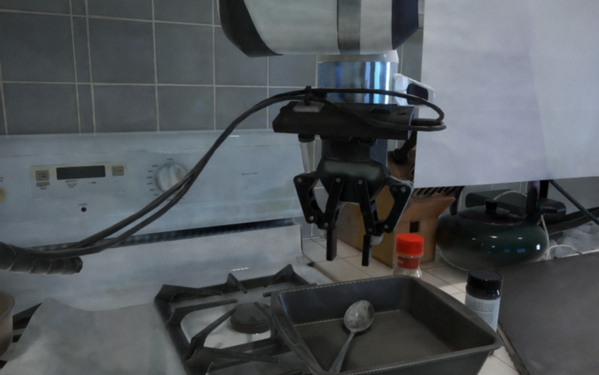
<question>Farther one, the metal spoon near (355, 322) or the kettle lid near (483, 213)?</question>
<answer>the kettle lid</answer>
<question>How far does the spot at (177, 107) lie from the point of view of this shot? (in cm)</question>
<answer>93.1 cm</answer>
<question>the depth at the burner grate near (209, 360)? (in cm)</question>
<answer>61.3 cm</answer>
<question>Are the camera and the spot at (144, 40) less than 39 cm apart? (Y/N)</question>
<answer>N</answer>
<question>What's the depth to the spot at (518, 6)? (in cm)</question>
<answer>80.5 cm</answer>
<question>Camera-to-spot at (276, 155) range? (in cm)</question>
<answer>92.9 cm</answer>
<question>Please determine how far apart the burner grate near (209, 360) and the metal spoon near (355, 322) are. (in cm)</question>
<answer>19.9 cm</answer>
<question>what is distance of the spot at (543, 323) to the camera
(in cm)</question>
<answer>67.6 cm</answer>
